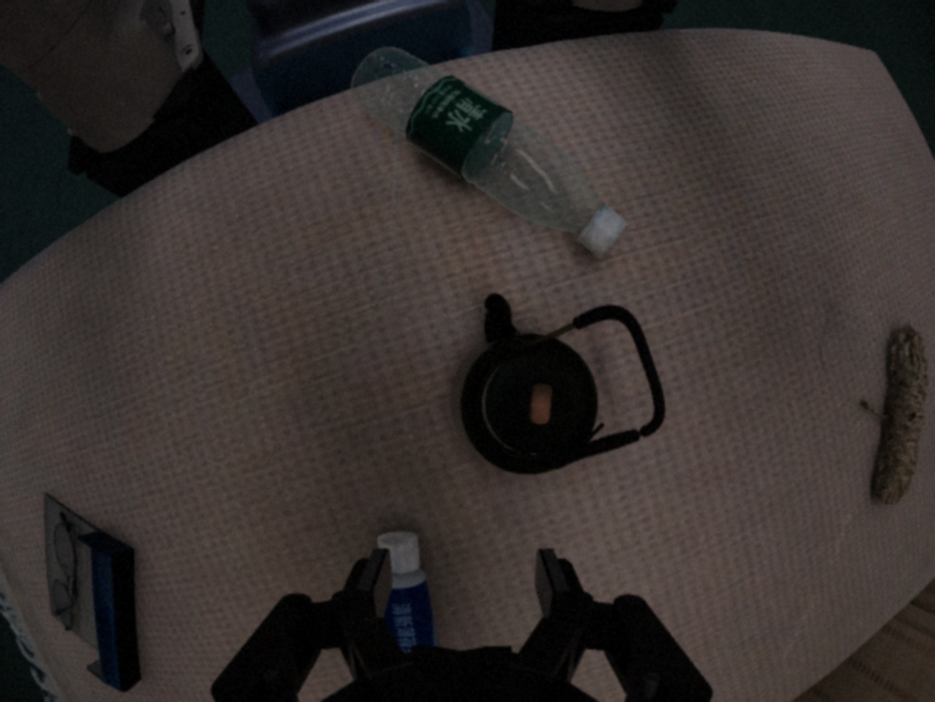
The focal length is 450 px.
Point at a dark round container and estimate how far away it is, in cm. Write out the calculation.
Pixel: (471, 401)
Opposite edges: (454, 378), (664, 398)
Apparent span = sqrt((664 - 454)^2 + (398 - 378)^2) = 211 px
Physical span ≈ 12.8 cm
Distance = focal length * physical span / apparent span = 450 * 12.8 / 211 = 27.3 cm
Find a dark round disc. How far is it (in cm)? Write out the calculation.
Pixel: (536, 391)
Opposite edges: (536, 351), (536, 454)
Apparent span = 454 - 351 = 103 px
Physical span ≈ 6.1 cm
Distance = focal length * physical span / apparent span = 450 * 6.1 / 103 = 26.7 cm
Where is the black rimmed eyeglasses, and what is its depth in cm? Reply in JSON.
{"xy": [63, 544], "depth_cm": 28.2}
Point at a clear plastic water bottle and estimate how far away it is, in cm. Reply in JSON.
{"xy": [453, 111], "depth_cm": 26.8}
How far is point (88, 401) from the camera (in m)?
0.308
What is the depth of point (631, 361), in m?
0.319
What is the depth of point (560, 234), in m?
0.325
